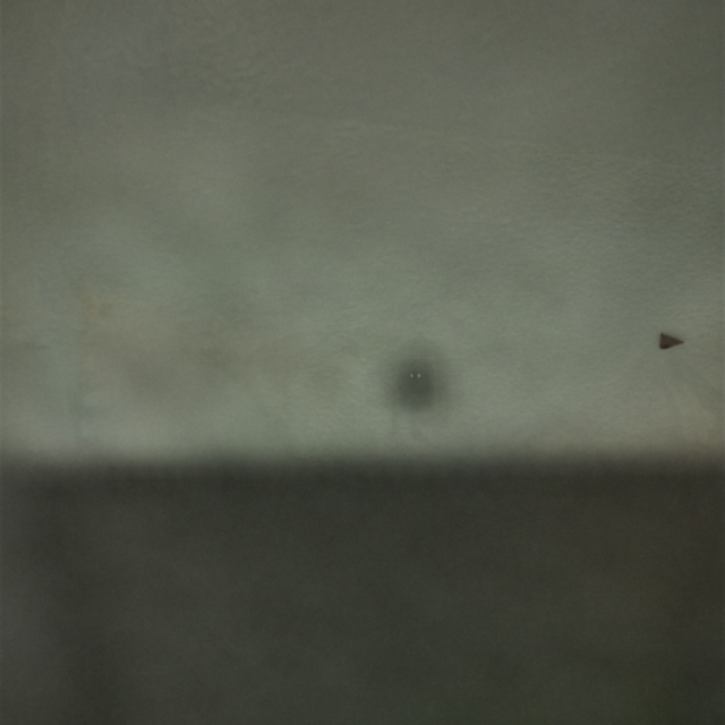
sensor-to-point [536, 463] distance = 2.71m
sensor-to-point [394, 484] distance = 2.77m
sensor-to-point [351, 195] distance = 2.48m
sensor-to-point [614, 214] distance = 2.45m
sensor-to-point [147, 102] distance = 2.43m
